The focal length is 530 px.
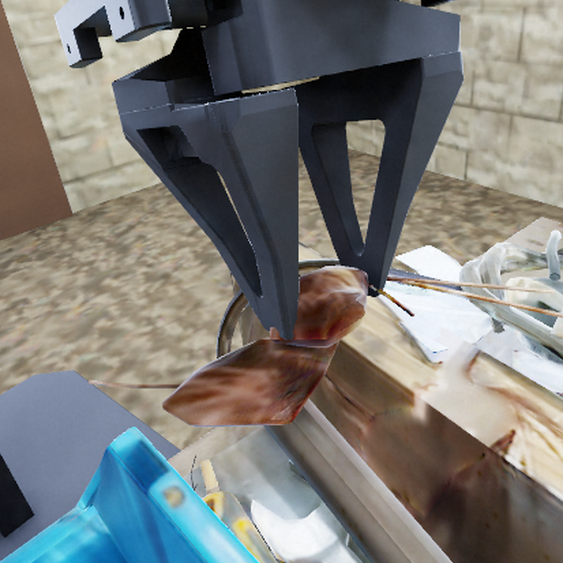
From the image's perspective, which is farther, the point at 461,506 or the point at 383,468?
the point at 383,468

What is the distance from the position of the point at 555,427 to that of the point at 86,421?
1.02 metres

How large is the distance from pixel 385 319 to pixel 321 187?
3.71 inches

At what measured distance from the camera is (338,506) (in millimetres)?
180

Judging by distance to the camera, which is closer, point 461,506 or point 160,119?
point 160,119

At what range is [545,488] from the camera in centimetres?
17.4

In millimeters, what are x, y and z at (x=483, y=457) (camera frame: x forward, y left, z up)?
(194, -74, -64)

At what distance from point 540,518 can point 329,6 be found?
0.574 ft

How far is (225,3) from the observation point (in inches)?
4.55

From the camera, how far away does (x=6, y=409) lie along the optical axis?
112.3 centimetres

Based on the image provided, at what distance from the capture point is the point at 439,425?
20.9 cm

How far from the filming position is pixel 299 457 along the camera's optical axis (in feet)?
0.63

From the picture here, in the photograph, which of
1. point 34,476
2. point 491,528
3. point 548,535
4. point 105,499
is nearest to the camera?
point 548,535

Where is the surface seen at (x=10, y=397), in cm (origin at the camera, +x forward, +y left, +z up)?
(115.3, 56.9, -24.3)

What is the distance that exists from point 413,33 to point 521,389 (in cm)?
14.5

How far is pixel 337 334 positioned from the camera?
163mm

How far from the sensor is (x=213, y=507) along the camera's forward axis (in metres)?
0.27

